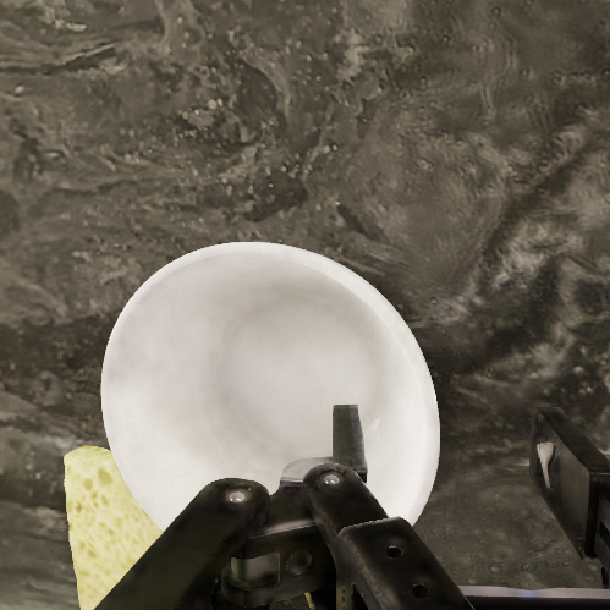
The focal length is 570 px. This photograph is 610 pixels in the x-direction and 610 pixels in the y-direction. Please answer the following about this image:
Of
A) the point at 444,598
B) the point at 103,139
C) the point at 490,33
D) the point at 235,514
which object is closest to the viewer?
the point at 444,598

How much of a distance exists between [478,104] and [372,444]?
0.131 m

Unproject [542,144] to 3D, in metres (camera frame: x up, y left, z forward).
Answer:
(0.055, -0.081, 0.191)

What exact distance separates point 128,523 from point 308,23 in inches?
8.62

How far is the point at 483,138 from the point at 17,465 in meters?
0.270

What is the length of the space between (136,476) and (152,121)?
0.139 metres

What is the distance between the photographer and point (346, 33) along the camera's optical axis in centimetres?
20.3

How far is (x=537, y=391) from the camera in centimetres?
21.1

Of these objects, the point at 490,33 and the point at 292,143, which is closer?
the point at 490,33

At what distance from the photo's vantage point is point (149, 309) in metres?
0.203

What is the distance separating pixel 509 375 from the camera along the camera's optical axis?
0.212 metres

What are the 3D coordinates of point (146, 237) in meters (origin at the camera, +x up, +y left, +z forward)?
(0.029, 0.068, 0.247)

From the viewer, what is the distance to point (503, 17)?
0.186 meters

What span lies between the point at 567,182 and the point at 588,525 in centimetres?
11.5

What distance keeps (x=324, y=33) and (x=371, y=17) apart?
1.8 cm

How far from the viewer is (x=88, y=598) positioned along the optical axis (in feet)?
0.905

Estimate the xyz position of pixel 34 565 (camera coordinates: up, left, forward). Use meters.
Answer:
(-0.135, 0.140, 0.309)

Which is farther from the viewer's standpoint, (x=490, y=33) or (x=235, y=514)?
(x=490, y=33)

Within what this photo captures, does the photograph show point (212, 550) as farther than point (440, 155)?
No

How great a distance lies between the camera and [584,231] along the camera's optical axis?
0.193 meters

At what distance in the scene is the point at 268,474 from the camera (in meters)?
0.236

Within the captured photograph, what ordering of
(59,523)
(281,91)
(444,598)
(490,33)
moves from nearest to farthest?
1. (444,598)
2. (490,33)
3. (281,91)
4. (59,523)

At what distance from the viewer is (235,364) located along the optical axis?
0.239 m
